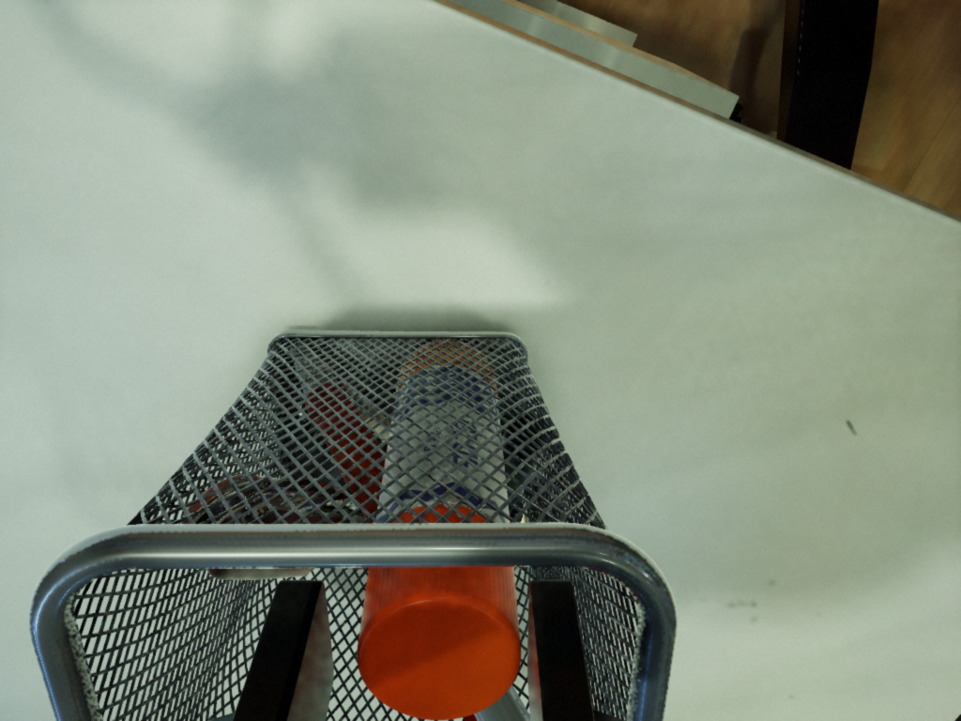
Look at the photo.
Looking at this frame, how far are the fingertips from the point at (x=349, y=59)? Use a full sentence.
The distance from the fingertips to the point at (x=349, y=59) is 12.9 cm.
Where does the point at (x=922, y=238) lie vertically with respect to the gripper's line of approach, according to the wrist camera? Use a full sentence.
To line the gripper up with the point at (x=922, y=238) in its own frame, it must move 3.4 cm up.
Find: distance between gripper tips and the point at (x=813, y=352). Use a full sentence.
Distance from the claw tips to the point at (x=813, y=352) is estimated at 14.6 cm.
By how much should the gripper move forward to bring its tips level with the point at (x=922, y=238)? Use a full sentence.
The forward offset of the point at (x=922, y=238) from the gripper's fingertips along the tool axis is 10.5 cm.
how far left-right is the point at (x=922, y=238) relative to the hand
Use a full sentence.
Seen from the wrist camera, the point at (x=922, y=238) is offset from the fingertips by 12.5 cm right.
